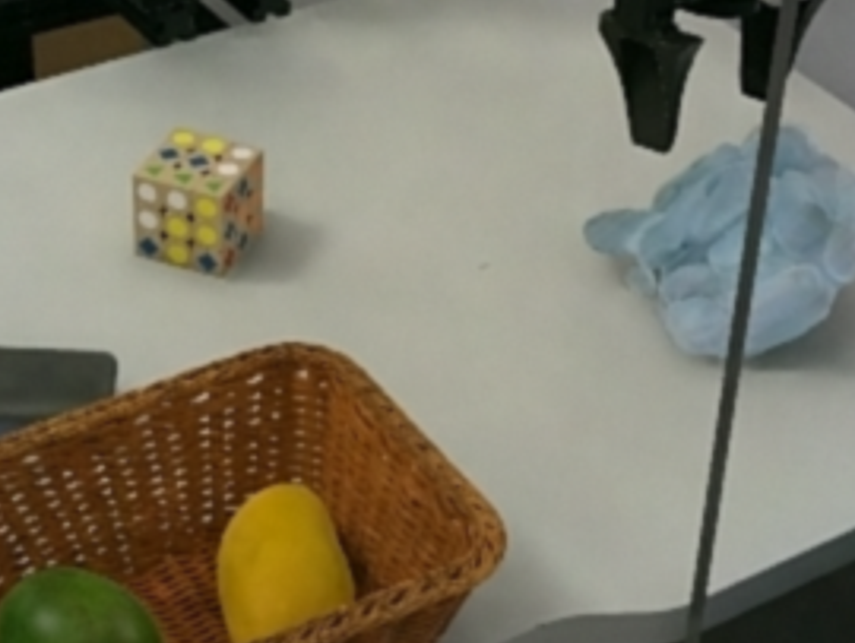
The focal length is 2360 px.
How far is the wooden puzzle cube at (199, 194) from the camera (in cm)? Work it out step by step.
Real size ≈ 7.7 cm
Edge pixels: (180, 266), (215, 136)
Size in the image = √((215 - 180)² + (266 - 136)²) = 135 px
Depth = focal length · real size / size in the image = 2360 · 7.7 / 135 = 134.6 cm
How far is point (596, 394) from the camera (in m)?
1.284
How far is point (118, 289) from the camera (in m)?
1.333
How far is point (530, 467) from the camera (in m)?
1.232
